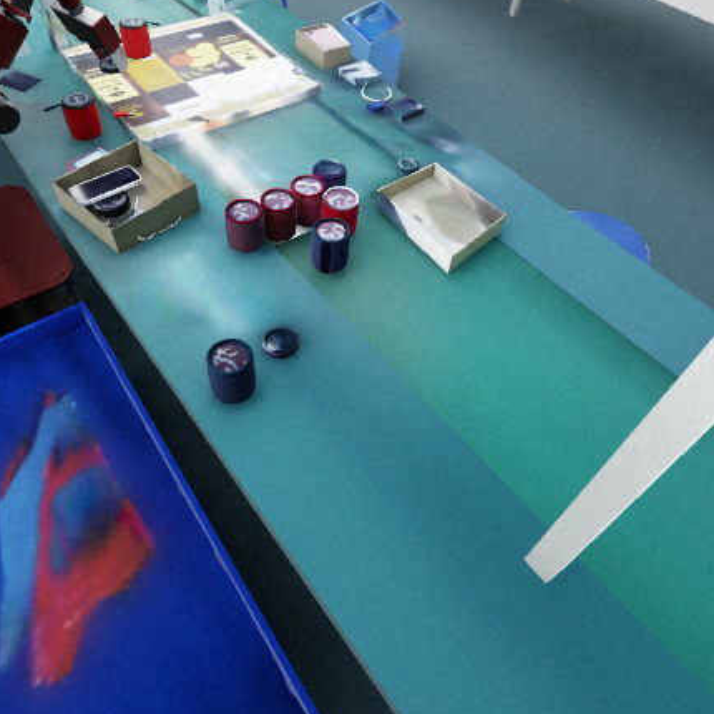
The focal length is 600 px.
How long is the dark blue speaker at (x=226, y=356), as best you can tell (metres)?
0.11
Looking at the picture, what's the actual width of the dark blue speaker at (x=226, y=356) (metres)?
0.07
